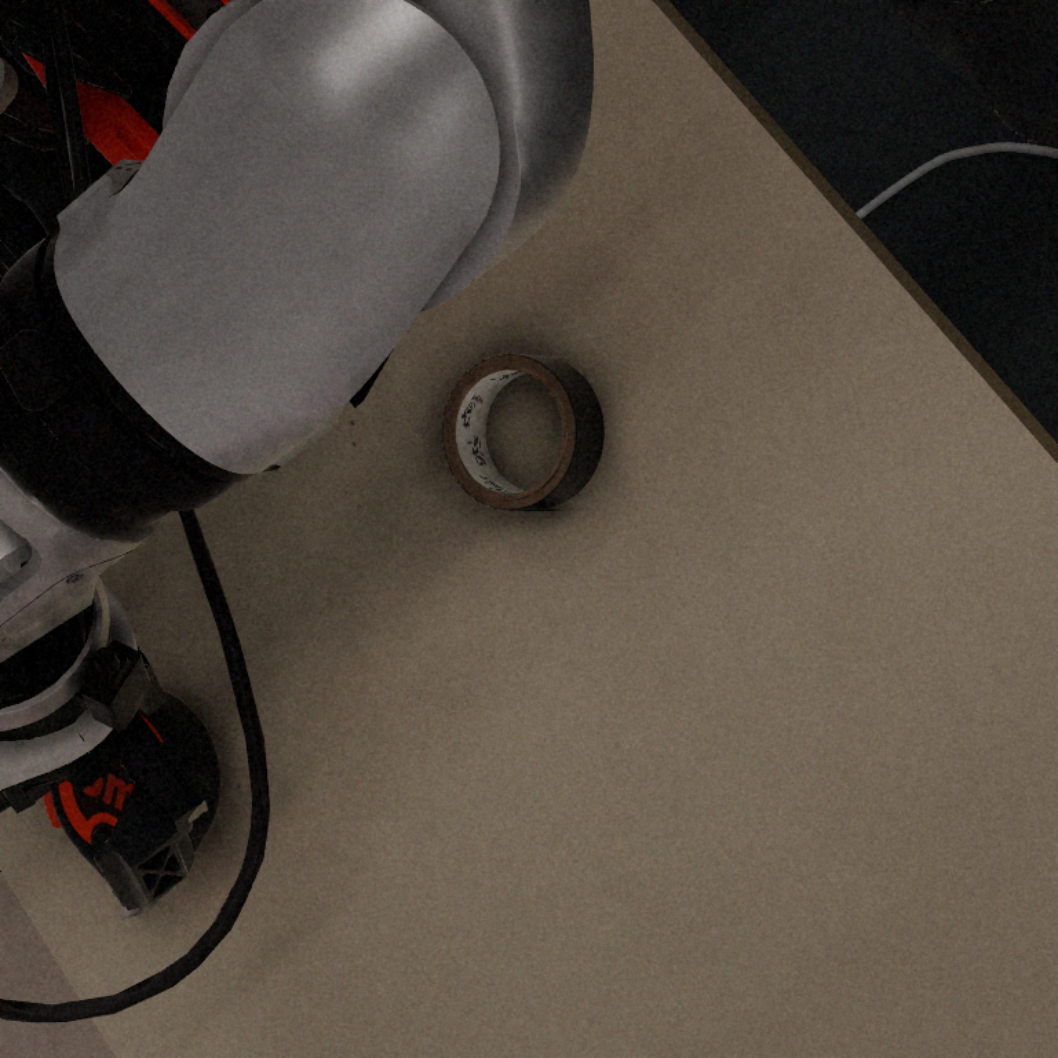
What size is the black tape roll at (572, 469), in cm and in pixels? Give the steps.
Actual span ≈ 5.0 cm
Edges: (442, 432), (604, 432)
Span in pixels = 604 − 442 = 162 px
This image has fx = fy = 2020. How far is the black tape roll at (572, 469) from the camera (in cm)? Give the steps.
Distance from the camera = focal length × actual span / span in pixels = 2020 × 5.0 / 162 = 62.3 cm
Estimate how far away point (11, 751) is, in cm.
54.8
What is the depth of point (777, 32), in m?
1.402
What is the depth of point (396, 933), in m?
0.654
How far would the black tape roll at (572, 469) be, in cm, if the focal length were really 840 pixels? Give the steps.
Distance from the camera = focal length × actual span / span in pixels = 840 × 5.0 / 162 = 25.9 cm
